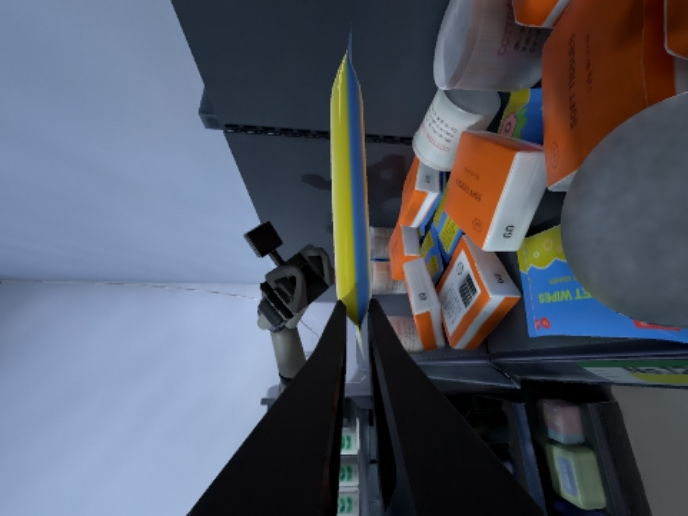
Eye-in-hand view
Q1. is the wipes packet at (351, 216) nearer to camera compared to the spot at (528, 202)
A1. yes

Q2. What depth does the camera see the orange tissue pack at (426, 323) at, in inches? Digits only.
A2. 14.8

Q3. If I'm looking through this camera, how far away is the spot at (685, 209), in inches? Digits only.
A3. 3.3

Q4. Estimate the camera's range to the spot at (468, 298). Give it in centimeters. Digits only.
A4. 29.9

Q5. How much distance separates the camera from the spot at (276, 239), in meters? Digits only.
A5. 0.433

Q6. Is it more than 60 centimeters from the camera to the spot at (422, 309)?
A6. no

